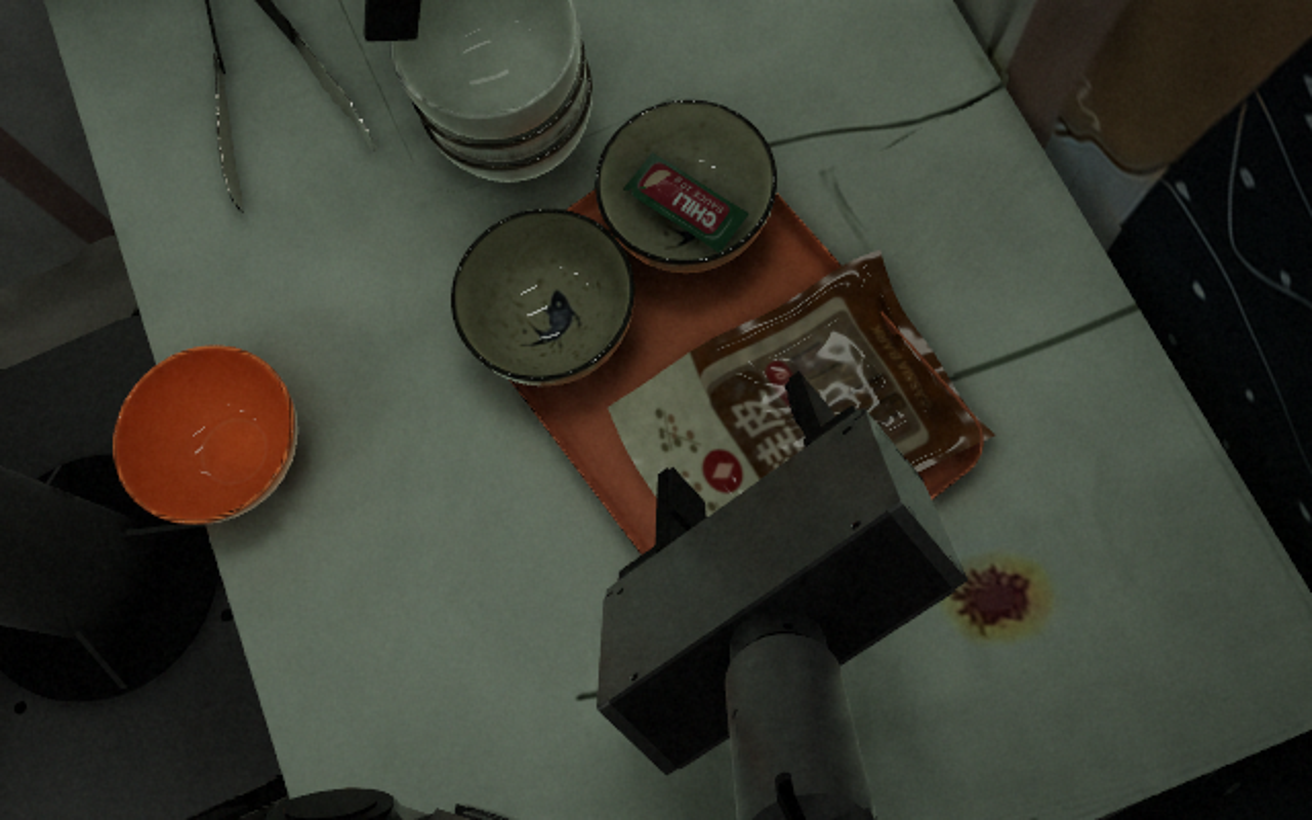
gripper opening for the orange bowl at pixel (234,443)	12 centimetres.
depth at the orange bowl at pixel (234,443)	78 centimetres.
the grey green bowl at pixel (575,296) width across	11 centimetres.
